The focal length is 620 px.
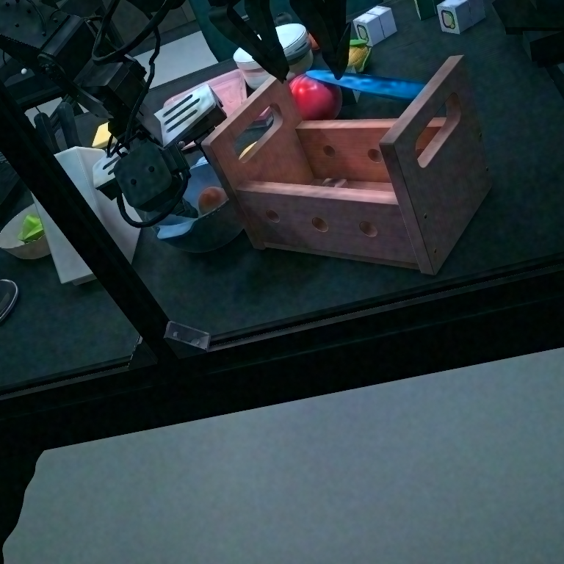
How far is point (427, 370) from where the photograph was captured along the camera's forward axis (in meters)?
0.556

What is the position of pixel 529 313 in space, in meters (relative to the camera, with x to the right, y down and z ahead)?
(0.186, 0.023, 0.465)

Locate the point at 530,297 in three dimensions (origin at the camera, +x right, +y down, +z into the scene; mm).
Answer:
(186, 12, 463)

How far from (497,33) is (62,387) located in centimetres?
67.7

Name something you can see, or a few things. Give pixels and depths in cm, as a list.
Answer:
- long blue toy [393,85]: 72.4 cm
- dark green block [429,10]: 91.3 cm
- wooden toolbox [420,195]: 47.6 cm
- white block [473,4]: 82.8 cm

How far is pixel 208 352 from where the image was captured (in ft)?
1.721

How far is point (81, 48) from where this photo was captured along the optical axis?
1.768ft

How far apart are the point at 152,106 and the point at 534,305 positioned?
0.830 meters

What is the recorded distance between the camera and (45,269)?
78.8 centimetres

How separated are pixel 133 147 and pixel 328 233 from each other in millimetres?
189

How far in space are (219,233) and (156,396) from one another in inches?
7.18

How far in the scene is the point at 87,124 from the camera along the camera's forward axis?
1160mm

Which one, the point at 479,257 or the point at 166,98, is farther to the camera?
the point at 166,98

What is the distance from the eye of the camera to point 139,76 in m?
0.565

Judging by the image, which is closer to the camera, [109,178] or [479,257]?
[479,257]

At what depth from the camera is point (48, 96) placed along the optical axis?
52.74 inches

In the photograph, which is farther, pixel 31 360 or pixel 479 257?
pixel 31 360

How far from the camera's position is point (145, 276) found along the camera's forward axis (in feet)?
2.255
